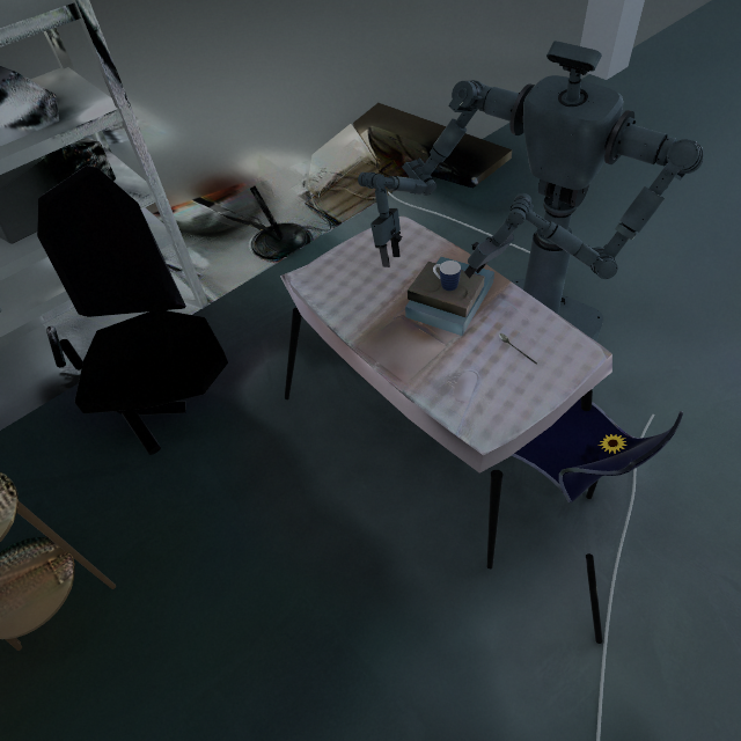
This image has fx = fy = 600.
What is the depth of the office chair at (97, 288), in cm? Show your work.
Actual size ≈ 113.6 cm
Edges: (42, 194), (171, 413)
Apparent size = sqrt((171 - 42)^2 + (413 - 194)^2) = 254 px
Distance = focal length * actual size / apparent size = 600 * 113.6 / 254 = 268.3 cm
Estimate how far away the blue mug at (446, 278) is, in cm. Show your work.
Actual size ≈ 11.0 cm
Edges: (446, 260), (446, 290)
Apparent size = 290 - 260 = 30 px
Distance = focal length * actual size / apparent size = 600 * 11.0 / 30 = 220.0 cm
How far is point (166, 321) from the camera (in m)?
2.84
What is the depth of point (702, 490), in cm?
262.9
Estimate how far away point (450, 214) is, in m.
3.97
